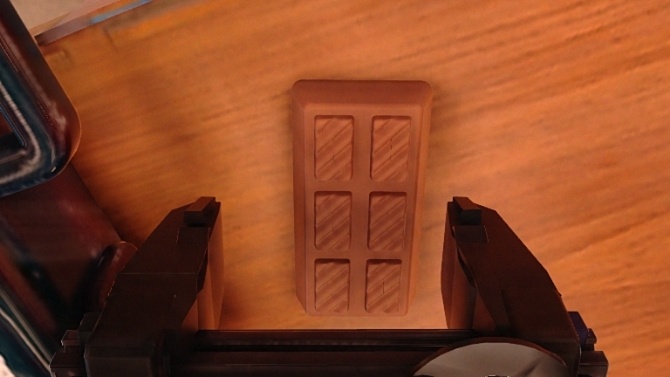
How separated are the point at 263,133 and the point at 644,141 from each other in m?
0.10

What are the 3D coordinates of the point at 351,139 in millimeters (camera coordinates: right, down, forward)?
(4, -12, 169)

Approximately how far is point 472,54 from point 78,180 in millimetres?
105

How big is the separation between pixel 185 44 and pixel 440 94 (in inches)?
2.50

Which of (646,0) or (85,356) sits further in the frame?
(646,0)

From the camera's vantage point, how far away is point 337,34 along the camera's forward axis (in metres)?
0.17

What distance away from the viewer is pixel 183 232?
0.15m

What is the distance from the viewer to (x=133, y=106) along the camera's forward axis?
0.18 m

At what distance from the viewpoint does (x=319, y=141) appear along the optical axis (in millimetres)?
169

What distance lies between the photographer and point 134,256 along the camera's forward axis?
143 millimetres

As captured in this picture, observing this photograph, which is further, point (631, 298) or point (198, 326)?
point (631, 298)

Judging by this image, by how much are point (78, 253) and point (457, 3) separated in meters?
0.11

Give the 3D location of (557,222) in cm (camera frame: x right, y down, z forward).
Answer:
(6.1, 0.9, 19.6)

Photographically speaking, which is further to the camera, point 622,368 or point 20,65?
point 622,368

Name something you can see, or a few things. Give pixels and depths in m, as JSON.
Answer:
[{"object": "brown chocolate bar", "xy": [342, 256], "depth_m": 0.188}]

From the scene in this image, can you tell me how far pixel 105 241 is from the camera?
0.19m

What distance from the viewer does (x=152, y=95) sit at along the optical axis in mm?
177

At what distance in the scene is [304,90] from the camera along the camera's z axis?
171mm
